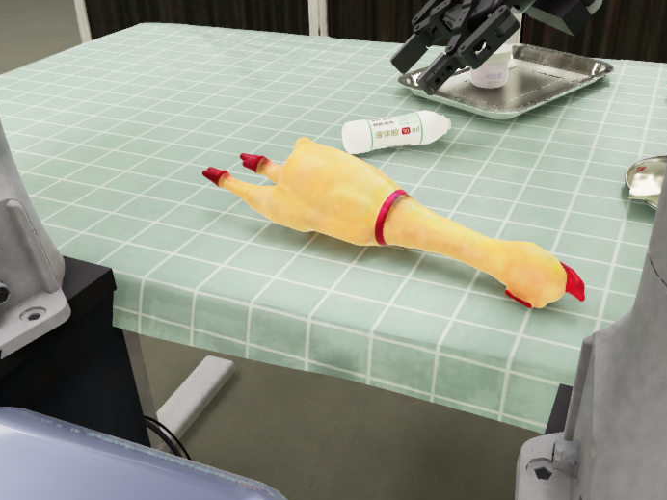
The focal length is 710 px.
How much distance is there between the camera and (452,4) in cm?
71.3

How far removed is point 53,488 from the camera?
0.343 meters

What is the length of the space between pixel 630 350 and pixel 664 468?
51mm

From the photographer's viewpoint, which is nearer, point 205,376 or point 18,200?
point 18,200

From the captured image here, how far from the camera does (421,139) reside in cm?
74.3

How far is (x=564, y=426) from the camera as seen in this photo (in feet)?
1.244

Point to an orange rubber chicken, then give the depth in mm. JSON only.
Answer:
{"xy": [331, 190], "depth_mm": 553}

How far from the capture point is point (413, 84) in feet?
2.978

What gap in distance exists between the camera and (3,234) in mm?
466

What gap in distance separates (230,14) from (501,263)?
1210mm

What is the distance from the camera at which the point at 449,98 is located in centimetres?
82.9

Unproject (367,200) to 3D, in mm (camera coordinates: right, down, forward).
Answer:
(26, -38, 545)

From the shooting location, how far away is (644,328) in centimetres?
26.9

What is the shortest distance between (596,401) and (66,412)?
1.336ft

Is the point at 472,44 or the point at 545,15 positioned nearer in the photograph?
the point at 472,44

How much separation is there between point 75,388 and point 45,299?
88 mm

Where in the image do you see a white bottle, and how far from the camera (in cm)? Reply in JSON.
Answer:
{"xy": [371, 133], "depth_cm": 72.6}

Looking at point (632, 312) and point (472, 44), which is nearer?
point (632, 312)

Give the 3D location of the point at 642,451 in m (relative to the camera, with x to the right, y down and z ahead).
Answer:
(0.111, 0.072, 0.251)
